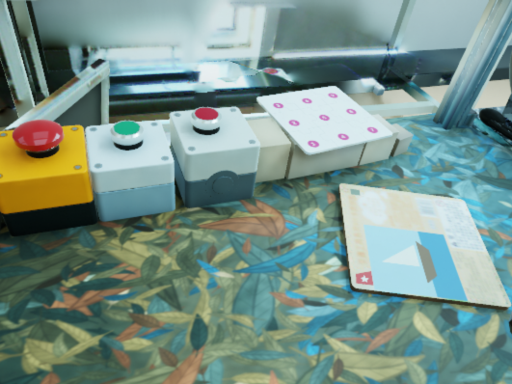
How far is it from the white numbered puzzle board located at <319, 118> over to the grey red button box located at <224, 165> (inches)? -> 5.8 inches.
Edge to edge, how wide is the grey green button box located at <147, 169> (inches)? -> 2.8 inches.
